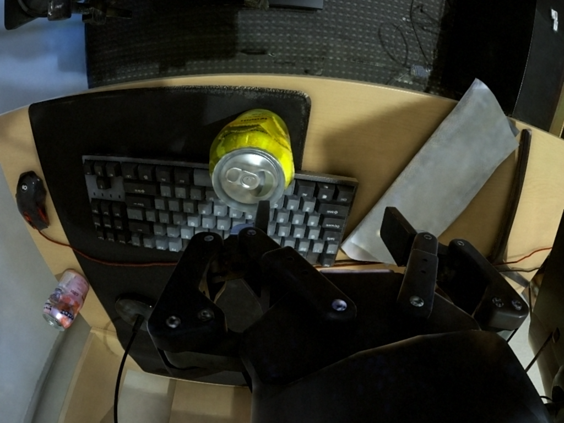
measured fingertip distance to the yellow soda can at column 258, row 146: 64mm
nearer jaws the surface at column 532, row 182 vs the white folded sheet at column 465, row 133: The white folded sheet
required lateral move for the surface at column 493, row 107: Right
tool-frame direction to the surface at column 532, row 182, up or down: Down
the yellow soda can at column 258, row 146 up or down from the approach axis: Up
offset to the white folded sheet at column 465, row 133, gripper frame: 196mm right, 44mm up, 124mm forward
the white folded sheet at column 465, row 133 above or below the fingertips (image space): Above
